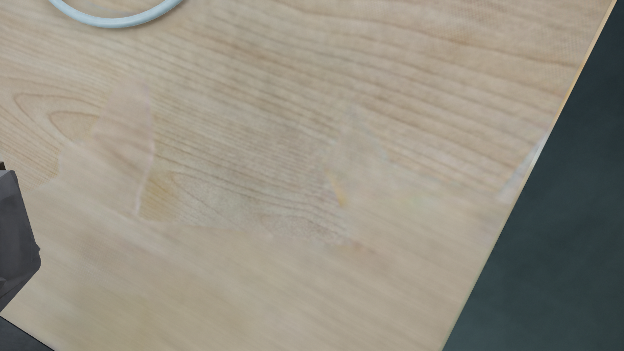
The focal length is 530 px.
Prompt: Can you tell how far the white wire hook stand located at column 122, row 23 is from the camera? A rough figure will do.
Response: 30 centimeters

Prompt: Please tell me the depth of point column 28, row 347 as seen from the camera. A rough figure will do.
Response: 68 centimeters

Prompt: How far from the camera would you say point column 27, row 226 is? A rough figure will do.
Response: 7 centimeters

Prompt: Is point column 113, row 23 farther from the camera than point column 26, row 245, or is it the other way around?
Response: Point column 113, row 23

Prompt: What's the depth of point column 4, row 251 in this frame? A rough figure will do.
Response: 7 centimeters

